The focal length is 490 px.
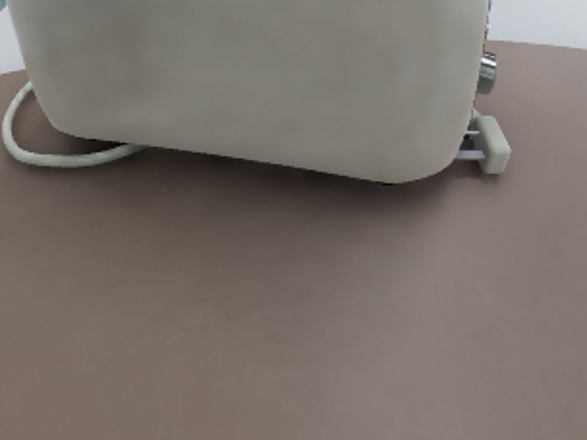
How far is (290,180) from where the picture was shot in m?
0.27

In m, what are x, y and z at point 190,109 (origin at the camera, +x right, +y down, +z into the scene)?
(-0.051, -0.056, 0.237)

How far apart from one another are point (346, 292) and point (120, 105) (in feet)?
0.50

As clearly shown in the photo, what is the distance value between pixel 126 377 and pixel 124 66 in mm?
148

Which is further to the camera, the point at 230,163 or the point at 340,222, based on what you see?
the point at 230,163

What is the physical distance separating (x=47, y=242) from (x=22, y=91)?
0.17 m

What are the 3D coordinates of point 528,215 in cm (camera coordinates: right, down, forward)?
(13.0, -0.4, 25.0)

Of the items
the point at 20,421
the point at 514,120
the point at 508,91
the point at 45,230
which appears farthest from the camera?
the point at 508,91

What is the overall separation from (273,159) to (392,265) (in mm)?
81

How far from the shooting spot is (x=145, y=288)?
0.748ft

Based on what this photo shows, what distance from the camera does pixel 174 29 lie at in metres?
0.20

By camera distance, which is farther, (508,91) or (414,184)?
(508,91)

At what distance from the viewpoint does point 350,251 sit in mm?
238

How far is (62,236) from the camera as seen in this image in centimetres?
25.2

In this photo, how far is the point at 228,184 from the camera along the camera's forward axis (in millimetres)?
271

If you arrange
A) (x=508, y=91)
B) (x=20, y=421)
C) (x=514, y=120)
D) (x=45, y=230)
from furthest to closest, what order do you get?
(x=508, y=91), (x=514, y=120), (x=45, y=230), (x=20, y=421)

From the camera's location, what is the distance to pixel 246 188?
268mm

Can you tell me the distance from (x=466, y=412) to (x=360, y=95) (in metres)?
0.14

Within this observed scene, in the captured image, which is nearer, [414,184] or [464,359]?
[464,359]

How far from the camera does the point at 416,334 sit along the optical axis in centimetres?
20.7

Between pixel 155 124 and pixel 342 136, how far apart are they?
10.1 cm

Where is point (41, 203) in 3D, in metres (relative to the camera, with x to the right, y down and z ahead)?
(-0.152, -0.012, 0.269)

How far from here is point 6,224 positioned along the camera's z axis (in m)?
0.26
